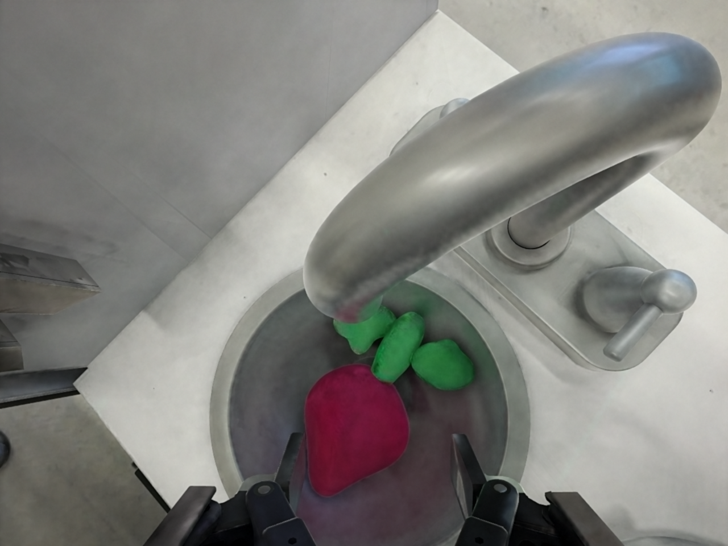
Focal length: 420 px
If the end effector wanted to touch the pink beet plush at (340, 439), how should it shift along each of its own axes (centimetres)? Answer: Left by 2cm, down by 1cm, forward by 2cm
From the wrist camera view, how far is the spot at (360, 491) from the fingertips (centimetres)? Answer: 8cm
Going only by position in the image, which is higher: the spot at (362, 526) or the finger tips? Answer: The finger tips
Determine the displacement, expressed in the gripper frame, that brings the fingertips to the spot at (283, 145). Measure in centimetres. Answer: Left by 5cm, up by 14cm, forward by 5cm
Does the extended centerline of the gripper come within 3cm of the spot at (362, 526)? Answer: No
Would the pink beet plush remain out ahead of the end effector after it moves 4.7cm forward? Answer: No
